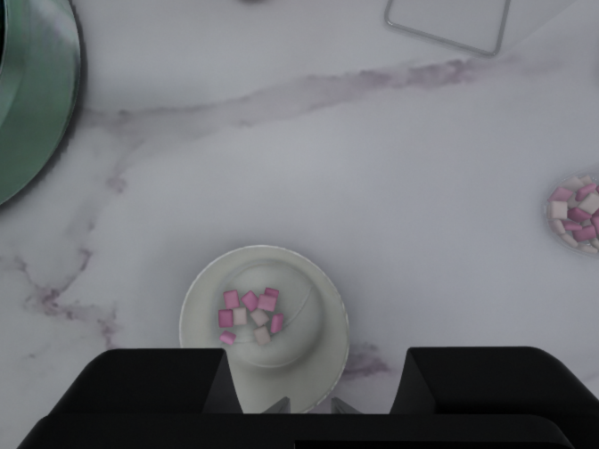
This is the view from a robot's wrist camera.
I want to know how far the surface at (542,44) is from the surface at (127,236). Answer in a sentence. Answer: The surface at (127,236) lies at a distance from the surface at (542,44) of about 38.8 cm.
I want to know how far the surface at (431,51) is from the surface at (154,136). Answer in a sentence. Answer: The surface at (154,136) lies at a distance from the surface at (431,51) of about 24.8 cm.
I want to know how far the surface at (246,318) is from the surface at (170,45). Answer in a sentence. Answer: The surface at (170,45) lies at a distance from the surface at (246,318) of about 24.2 cm.
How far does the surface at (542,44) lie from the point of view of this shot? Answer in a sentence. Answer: Relative to the camera, the surface at (542,44) sits at a depth of 28.5 cm.
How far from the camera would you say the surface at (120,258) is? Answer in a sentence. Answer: The surface at (120,258) is at a depth of 27.9 cm.
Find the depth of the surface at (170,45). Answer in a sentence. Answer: The surface at (170,45) has a depth from the camera of 28.0 cm.
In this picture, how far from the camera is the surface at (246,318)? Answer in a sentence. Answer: The camera depth at the surface at (246,318) is 27.3 cm.
